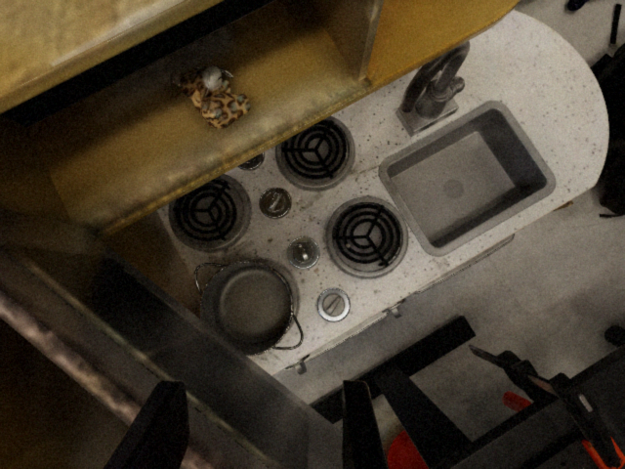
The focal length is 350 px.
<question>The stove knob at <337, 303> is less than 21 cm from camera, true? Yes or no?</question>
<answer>No</answer>
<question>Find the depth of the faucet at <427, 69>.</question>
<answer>40.3 cm</answer>
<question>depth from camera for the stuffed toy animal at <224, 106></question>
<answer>30.8 cm</answer>
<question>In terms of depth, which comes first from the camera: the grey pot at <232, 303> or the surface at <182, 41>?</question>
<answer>The surface at <182, 41></answer>
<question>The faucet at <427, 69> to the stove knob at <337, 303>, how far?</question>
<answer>33.7 cm</answer>
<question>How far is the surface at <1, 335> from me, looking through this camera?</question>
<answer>19.8 cm</answer>
